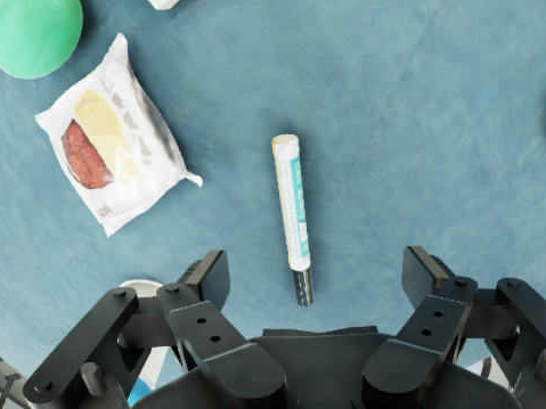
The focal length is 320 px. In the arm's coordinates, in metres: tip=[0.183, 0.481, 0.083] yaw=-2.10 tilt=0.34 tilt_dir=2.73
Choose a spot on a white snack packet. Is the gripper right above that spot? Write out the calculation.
White snack packet: at (107, 171)
Where the gripper would land: (307, 183)
Gap right in the picture: about -0.126 m
Gap up in the picture: about 0.029 m
Picture right, in the arm's axes = (cos(yaw), sin(yaw)) = (cos(-2.10), sin(-2.10)) = (-0.505, -0.863)
Picture up, in the arm's axes = (-sin(yaw), cos(yaw)) = (0.863, -0.505)
Move = gap right * picture right + gap up * picture up = -0.126 * (-0.505, -0.863) + 0.029 * (0.863, -0.505) = (0.089, 0.094) m
Goal = tip + move = (0.183, 0.481) + (0.089, 0.094) = (0.272, 0.575) m
Distance to move = sqrt(0.089^2 + 0.094^2) = 0.129 m
Lined up (within 0.02 m)? 0.129 >= 0.02, so no
